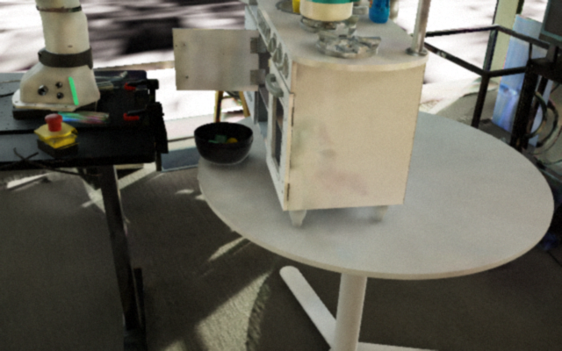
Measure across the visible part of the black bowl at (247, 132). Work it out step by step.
True span ~ 16.8 cm
Edge pixels: (194, 136), (252, 136)
Span in the image = 252 - 194 = 58 px
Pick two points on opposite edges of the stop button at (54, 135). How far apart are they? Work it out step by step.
True span ~ 10.3 cm
Edge pixels: (42, 126), (76, 152)
Span in the image = sqrt((76 - 42)**2 + (152 - 126)**2) = 43 px
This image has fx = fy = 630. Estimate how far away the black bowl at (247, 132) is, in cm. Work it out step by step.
Depth = focal length * true span / span in the image = 630 * 16.8 / 58 = 182.5 cm
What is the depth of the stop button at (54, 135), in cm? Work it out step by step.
Depth = focal length * true span / span in the image = 630 * 10.3 / 43 = 150.9 cm
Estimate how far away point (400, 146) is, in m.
1.450
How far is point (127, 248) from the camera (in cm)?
194.8
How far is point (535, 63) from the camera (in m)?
2.771
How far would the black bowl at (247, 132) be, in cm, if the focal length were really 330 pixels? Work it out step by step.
Depth = focal length * true span / span in the image = 330 * 16.8 / 58 = 95.6 cm
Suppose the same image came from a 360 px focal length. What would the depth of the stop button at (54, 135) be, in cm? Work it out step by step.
Depth = focal length * true span / span in the image = 360 * 10.3 / 43 = 86.2 cm
